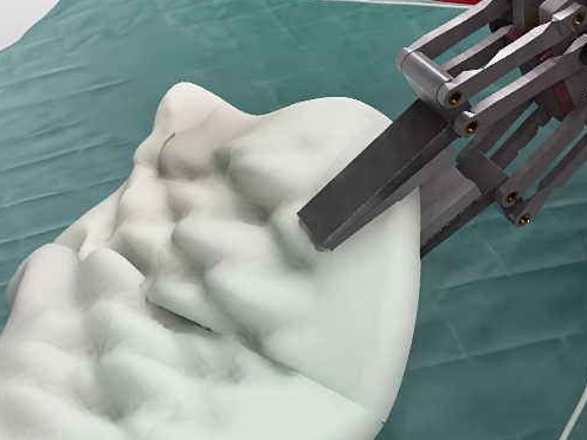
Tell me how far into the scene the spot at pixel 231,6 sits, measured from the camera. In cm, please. roughly 81.6 cm
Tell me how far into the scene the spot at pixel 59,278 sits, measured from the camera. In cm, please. roughly 41.7 cm
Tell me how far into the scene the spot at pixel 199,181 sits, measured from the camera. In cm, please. roughly 42.5 cm
